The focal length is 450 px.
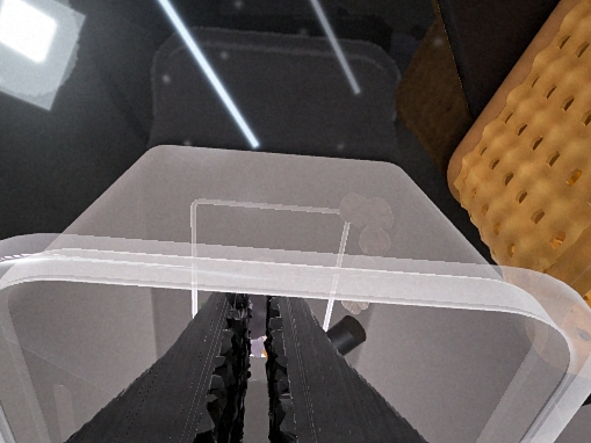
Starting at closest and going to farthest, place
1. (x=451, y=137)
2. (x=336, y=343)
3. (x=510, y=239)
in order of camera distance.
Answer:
(x=510, y=239)
(x=451, y=137)
(x=336, y=343)

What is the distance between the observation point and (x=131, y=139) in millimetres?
100

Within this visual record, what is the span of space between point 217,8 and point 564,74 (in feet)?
0.207

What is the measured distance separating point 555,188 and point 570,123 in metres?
0.011

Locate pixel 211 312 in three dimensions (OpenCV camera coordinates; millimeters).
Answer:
(-14, 15, 74)

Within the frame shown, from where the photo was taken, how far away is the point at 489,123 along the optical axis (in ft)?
0.314

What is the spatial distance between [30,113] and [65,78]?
12 millimetres

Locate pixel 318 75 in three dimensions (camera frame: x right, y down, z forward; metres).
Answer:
(0.005, -0.030, 0.094)

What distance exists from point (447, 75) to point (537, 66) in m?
0.016

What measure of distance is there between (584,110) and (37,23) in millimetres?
99

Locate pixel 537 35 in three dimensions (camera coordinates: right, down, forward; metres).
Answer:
(0.046, -0.036, 0.090)

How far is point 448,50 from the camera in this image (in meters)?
0.092

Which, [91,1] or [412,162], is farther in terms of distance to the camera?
[412,162]

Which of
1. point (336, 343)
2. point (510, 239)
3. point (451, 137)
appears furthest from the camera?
point (336, 343)

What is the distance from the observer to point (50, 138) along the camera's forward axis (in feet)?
0.326

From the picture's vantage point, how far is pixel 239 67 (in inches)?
3.64

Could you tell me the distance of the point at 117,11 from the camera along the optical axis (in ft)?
0.279

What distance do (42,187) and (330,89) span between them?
0.072 metres

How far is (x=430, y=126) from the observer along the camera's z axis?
101 millimetres

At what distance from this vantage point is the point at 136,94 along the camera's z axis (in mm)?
95

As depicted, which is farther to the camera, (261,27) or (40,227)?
(40,227)

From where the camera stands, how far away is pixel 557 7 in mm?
87
